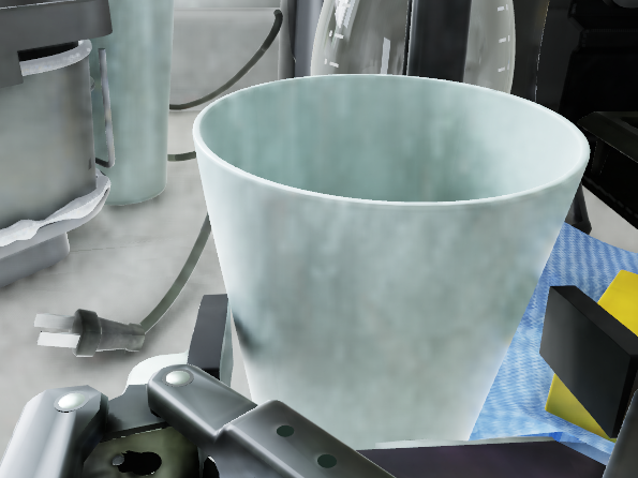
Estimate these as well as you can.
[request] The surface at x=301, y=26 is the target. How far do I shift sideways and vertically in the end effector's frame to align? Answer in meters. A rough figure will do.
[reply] Left: 0.01 meters, up: 0.07 meters
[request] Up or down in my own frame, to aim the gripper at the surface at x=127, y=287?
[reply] Down
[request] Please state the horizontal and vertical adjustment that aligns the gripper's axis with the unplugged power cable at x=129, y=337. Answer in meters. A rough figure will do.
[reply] Left: 0.09 meters, down: 0.05 meters
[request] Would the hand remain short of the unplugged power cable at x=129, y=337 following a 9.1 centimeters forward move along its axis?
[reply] No
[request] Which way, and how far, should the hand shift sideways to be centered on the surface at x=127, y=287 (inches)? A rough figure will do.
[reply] Left: 4 inches
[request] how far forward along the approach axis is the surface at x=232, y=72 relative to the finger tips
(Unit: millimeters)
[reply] 432 millimeters
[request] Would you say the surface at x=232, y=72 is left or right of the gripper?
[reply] Left
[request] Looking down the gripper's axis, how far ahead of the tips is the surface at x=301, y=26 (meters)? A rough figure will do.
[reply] 0.26 meters
